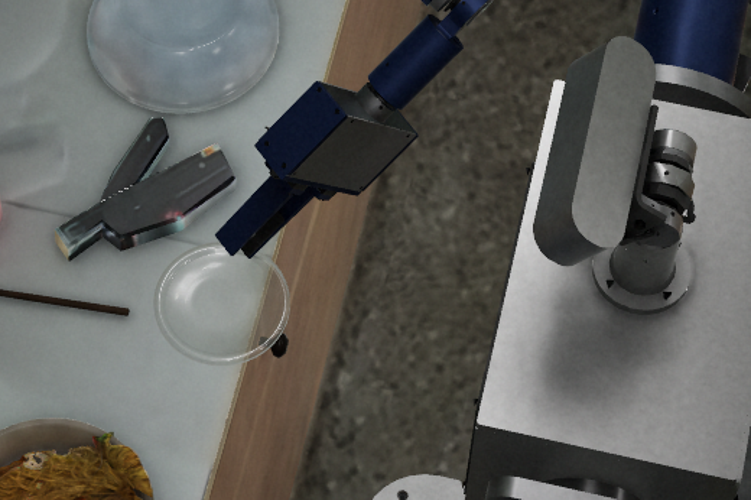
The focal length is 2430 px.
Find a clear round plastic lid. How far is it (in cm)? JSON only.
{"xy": [211, 296], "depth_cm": 231.6}
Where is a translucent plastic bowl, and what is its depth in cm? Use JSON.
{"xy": [179, 28], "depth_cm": 240.7}
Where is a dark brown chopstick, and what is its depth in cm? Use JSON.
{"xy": [78, 304], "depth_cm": 230.9}
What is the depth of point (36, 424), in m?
2.224
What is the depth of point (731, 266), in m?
1.676
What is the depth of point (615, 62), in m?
1.560
